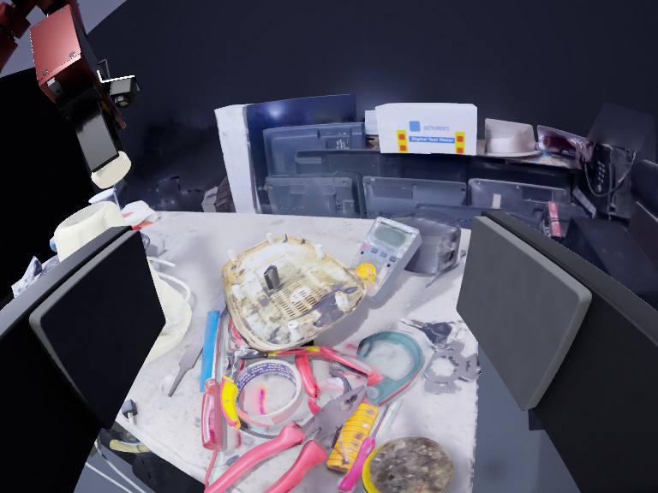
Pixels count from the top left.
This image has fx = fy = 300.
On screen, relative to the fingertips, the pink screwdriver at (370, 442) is lower.
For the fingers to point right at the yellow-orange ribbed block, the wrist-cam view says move down.
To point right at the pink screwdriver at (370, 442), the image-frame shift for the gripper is down.
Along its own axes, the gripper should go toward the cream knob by 0.17 m left and 0.01 m up.
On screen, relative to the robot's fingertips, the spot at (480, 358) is lower.
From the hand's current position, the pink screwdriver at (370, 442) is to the right.
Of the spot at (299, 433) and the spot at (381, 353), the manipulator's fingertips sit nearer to the spot at (299, 433).
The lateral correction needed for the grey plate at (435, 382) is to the right.
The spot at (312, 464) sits 0.31 m from the gripper's fingertips.
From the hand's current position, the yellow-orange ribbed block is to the right.
